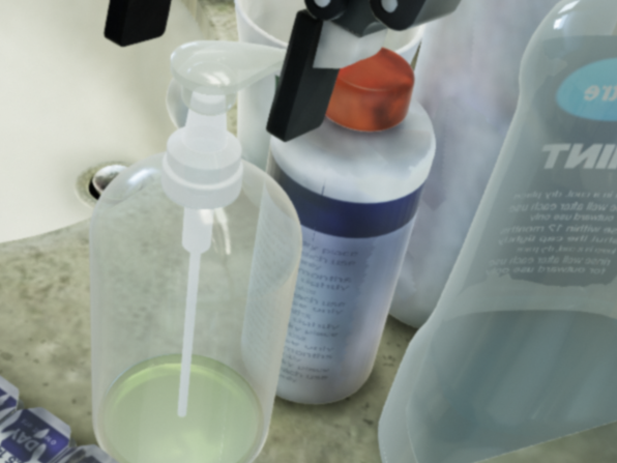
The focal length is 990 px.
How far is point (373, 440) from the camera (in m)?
0.42
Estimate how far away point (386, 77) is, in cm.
34.5
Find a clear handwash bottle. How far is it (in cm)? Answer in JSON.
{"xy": [150, 272], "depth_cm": 31.1}
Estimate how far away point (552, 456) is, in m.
0.33
